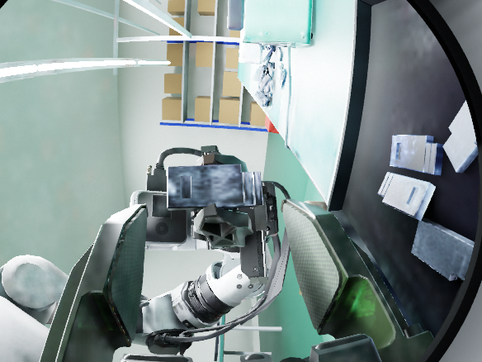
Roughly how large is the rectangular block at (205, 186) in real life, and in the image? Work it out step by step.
Physical size: about 4.1 cm
Edge pixels: (166, 188), (261, 185)
Size in the image = sqrt((261 - 166)^2 + (188 - 185)^2) = 95 px
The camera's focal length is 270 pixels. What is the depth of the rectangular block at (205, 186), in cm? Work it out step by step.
Distance = focal length * physical size / size in the image = 270 * 4.1 / 95 = 11.7 cm
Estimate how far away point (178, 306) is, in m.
0.299
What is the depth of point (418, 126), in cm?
11.9
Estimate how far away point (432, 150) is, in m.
0.101
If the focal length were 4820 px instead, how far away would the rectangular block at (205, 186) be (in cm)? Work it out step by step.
Distance = focal length * physical size / size in the image = 4820 * 4.1 / 95 = 208.0 cm
